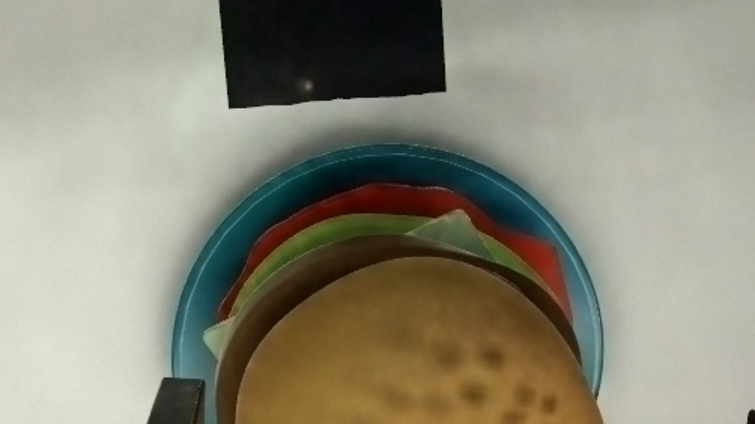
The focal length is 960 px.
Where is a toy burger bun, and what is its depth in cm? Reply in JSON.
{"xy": [412, 378], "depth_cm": 15.9}
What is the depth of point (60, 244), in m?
0.224
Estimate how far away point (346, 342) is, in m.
0.163
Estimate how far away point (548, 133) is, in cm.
21.9
